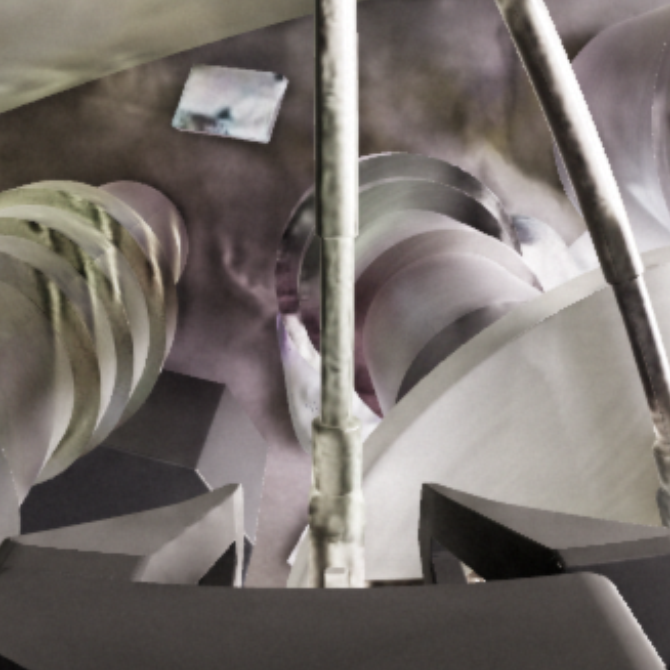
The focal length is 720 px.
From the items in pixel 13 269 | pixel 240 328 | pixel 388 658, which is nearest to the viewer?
pixel 388 658

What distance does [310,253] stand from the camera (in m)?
0.647

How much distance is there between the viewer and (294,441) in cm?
83.7

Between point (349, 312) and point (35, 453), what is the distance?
225 millimetres

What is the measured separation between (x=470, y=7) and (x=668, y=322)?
662 mm

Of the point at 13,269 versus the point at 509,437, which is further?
the point at 13,269

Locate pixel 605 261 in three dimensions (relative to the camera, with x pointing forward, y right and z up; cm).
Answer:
(13.8, 5.5, 1.4)

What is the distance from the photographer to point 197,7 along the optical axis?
19.96 inches

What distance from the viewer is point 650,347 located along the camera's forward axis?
142 millimetres

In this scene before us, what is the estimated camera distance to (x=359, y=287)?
499 millimetres

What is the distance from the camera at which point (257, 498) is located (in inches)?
26.44

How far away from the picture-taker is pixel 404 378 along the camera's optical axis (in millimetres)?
349

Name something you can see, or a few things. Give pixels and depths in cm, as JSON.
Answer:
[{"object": "long silver tap wrench", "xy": [330, 511], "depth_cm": 14.8}, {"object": "small silvery block", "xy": [240, 99], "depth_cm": 70.0}]

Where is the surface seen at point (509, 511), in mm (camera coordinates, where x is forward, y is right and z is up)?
(105, 26, -27)

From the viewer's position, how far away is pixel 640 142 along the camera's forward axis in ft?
1.784

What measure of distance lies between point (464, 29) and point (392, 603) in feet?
2.458

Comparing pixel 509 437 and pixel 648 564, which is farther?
pixel 509 437

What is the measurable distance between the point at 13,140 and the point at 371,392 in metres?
0.515
